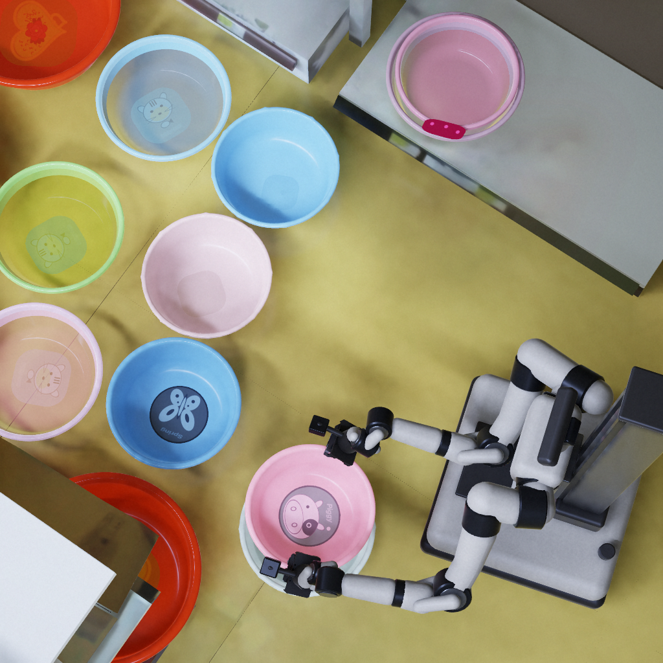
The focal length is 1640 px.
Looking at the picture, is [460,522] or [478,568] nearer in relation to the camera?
[478,568]

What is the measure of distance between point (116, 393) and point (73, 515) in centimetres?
56.3

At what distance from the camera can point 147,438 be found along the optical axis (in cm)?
436.2

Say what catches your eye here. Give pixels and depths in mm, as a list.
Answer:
- clear green basin [79,224]: 4523 mm
- light blue basin [288,184]: 4556 mm
- pale pink basin [213,253]: 4501 mm
- clear blue basin [169,96]: 4625 mm

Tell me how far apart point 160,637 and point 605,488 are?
3.680 feet

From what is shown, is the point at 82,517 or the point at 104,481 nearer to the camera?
the point at 82,517

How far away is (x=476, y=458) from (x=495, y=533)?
0.274m

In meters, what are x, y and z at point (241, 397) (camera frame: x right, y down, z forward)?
(-0.235, 0.173, 4.265)

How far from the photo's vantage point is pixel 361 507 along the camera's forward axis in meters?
4.141

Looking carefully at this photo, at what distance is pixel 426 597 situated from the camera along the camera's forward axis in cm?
377.5

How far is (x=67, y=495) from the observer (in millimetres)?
3802

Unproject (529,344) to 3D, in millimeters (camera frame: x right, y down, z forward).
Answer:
(458, 31, 3792)

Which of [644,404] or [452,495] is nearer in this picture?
[644,404]

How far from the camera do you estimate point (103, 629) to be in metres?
3.735

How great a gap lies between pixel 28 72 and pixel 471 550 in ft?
6.390

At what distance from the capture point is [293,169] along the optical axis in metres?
4.568

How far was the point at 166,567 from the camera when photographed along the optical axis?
415.5 centimetres

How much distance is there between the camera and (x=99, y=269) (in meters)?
4.358
